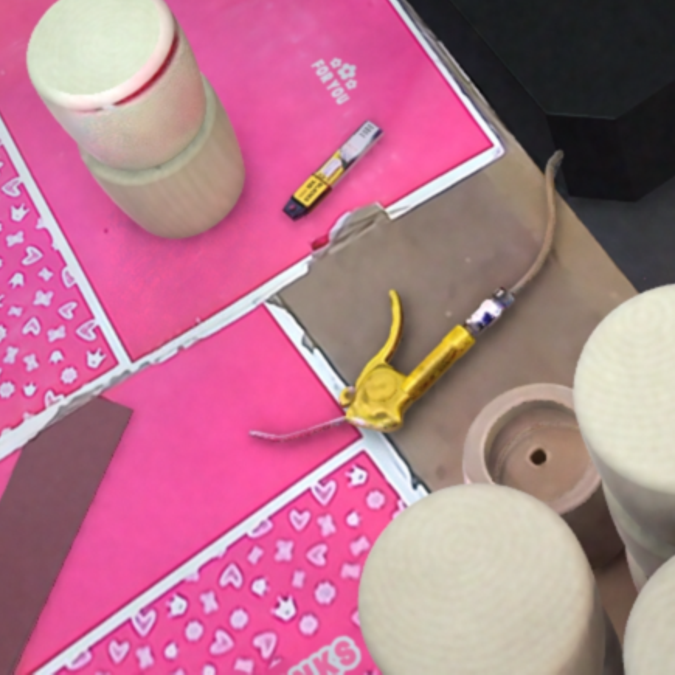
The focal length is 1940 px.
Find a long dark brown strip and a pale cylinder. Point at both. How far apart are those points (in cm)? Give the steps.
Long dark brown strip: at (58, 467), depth ≈ 182.5 cm
Pale cylinder: at (129, 96), depth ≈ 169.5 cm
Offset across the image ≈ 35.1 cm
Depth offset = 182.5 - 169.5 = 13.0 cm
Distance = √(offset across the image² + depth offset²) = √(35.1² + 13.0²) = 37.4 cm
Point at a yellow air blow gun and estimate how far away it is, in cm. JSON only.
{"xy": [385, 384], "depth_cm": 176.4}
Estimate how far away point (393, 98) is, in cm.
193.9
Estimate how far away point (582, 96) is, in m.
2.375
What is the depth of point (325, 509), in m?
1.743
